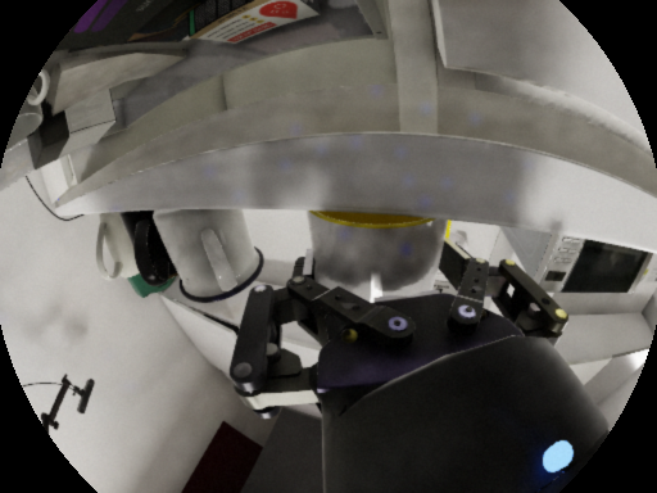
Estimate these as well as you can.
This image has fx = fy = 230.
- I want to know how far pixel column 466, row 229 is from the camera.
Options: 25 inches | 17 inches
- 25 inches
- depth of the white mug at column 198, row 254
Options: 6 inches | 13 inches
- 6 inches
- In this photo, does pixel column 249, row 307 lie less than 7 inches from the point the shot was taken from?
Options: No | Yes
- Yes
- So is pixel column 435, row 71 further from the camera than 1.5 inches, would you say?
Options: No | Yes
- Yes
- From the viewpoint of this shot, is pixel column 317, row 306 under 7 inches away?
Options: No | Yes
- Yes
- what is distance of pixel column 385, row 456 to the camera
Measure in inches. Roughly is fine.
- 1 inch
